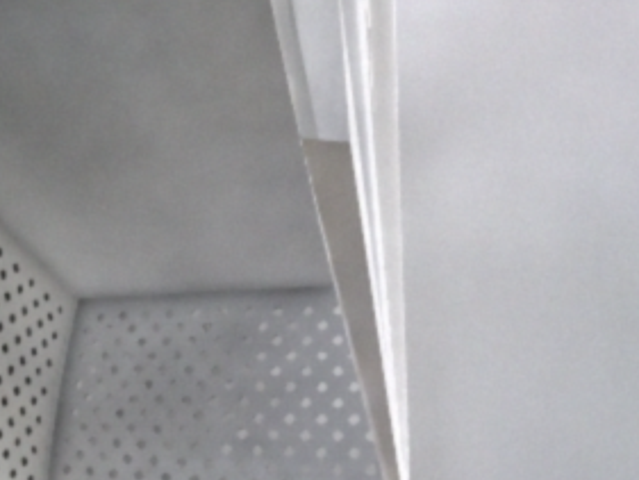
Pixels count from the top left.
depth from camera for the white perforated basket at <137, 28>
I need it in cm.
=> approximately 23.3 cm
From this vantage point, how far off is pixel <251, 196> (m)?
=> approximately 0.343 m
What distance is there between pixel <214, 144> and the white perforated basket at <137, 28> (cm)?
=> approximately 8.7 cm
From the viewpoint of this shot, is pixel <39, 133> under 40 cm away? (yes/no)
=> yes
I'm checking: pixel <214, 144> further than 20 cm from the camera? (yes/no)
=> yes
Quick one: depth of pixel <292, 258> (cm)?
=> approximately 40.7 cm
